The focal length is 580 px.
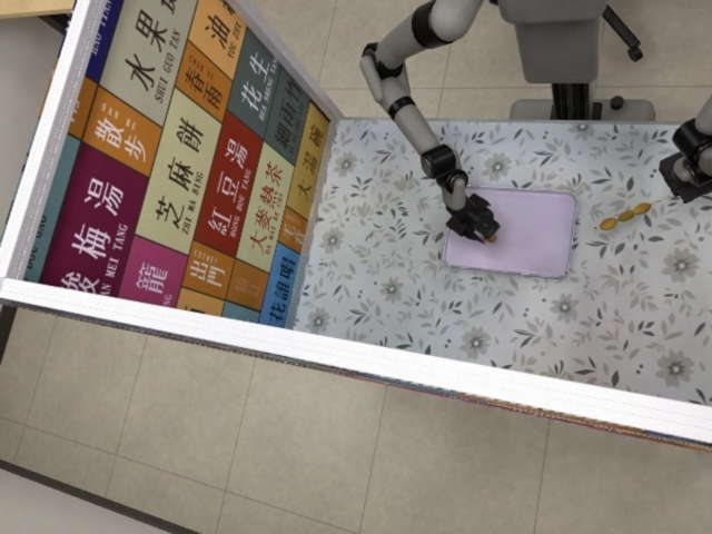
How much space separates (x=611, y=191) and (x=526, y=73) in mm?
344

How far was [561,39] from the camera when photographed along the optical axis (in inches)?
48.34

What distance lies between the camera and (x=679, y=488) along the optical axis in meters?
1.817

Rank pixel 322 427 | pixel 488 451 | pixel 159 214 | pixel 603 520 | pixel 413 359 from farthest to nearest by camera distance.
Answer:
pixel 322 427
pixel 488 451
pixel 603 520
pixel 159 214
pixel 413 359

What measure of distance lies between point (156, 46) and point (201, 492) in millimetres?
1910

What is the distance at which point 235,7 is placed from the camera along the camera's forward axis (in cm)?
127.8

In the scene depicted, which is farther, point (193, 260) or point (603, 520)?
point (603, 520)

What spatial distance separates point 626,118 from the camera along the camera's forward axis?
1.941 m

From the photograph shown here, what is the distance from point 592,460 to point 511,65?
1.529 m

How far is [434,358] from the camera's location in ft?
1.918

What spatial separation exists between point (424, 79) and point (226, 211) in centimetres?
144.8

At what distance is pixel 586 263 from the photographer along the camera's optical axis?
4.451 feet

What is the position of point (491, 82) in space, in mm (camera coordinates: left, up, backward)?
(-552, 751, -2374)

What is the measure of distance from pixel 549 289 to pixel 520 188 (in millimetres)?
261

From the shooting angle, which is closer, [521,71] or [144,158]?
[144,158]

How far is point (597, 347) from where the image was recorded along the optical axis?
130.6 cm

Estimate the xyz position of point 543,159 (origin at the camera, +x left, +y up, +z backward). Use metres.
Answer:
(-0.468, 0.268, -1.452)

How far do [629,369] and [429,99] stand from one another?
1536mm

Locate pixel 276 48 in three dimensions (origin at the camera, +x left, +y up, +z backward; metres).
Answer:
(0.193, 0.531, -1.414)

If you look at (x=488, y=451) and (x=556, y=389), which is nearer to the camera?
(x=556, y=389)

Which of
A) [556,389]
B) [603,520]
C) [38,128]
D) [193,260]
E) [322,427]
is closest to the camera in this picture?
[556,389]

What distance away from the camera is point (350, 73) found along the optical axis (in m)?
2.638

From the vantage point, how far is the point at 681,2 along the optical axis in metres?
2.167
